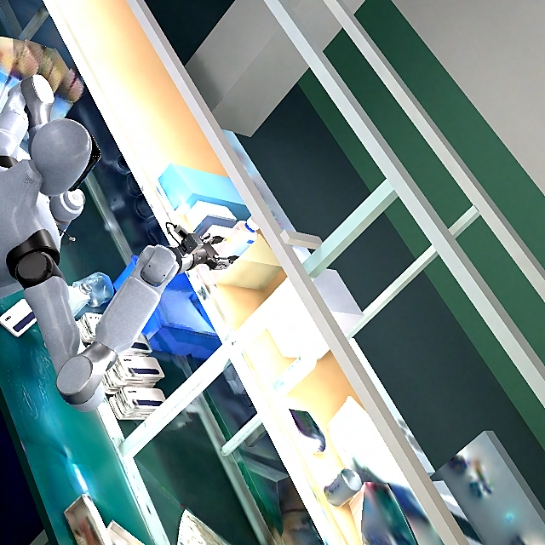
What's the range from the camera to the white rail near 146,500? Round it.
3.0 metres.
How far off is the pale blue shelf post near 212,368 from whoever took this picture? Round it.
2.9 metres.
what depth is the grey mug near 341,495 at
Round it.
2.6 metres.
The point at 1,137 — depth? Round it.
2.9 metres.
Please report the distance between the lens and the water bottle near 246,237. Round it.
2.8 metres.
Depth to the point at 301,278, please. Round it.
2.6 metres.
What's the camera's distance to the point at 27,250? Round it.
2.7 metres.
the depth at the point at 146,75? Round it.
3.7 metres.
